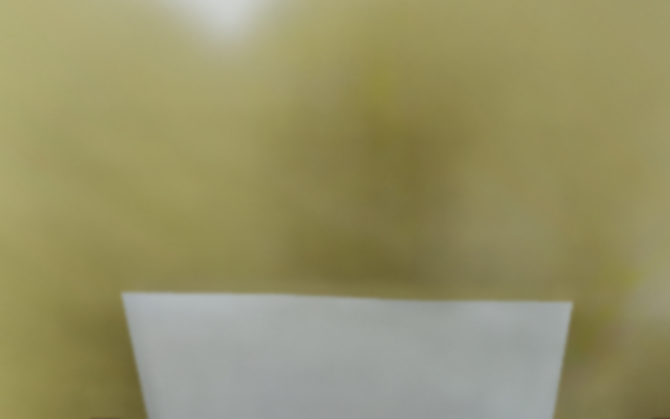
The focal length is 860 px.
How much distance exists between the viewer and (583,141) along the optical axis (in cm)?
11.9

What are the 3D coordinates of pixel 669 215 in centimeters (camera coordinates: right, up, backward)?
(4.9, -0.1, -12.5)

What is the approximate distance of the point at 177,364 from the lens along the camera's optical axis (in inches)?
5.66

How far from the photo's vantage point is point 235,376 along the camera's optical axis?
0.474ft

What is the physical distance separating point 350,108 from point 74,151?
40 mm

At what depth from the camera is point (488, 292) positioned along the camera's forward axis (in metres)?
0.14

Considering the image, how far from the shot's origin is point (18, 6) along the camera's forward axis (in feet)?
0.38

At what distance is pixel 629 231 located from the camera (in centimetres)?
12.7

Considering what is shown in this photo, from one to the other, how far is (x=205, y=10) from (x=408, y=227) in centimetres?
4.2

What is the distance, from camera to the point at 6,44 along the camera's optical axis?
0.12m

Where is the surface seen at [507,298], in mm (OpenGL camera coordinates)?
(27, -14, -135)

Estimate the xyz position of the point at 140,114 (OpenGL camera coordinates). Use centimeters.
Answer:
(-2.7, 1.3, -12.2)

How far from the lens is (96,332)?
0.14 meters

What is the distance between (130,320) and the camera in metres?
0.14
